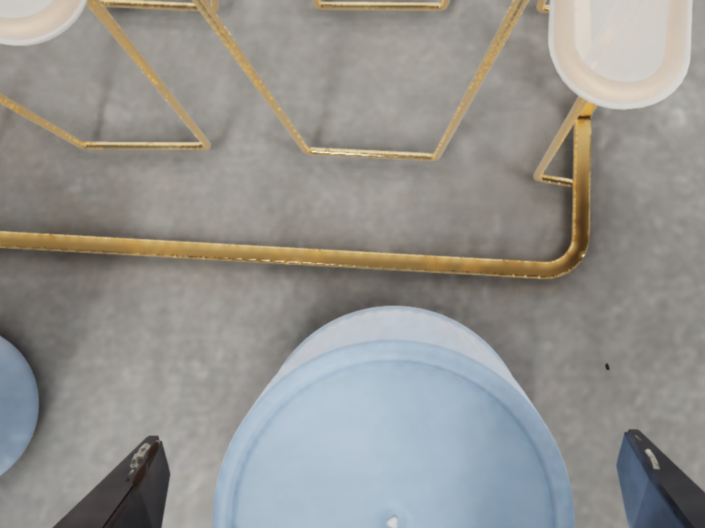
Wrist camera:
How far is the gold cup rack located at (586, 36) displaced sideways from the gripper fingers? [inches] 1.0 in to the right
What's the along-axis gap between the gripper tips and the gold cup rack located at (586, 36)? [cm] 0.5 cm
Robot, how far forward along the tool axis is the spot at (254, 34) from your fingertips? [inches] 6.5 in
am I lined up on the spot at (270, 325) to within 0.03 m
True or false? false
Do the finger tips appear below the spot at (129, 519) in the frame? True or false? false
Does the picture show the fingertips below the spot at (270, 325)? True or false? true
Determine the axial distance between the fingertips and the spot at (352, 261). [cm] 10.8 cm
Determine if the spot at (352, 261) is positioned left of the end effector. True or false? true
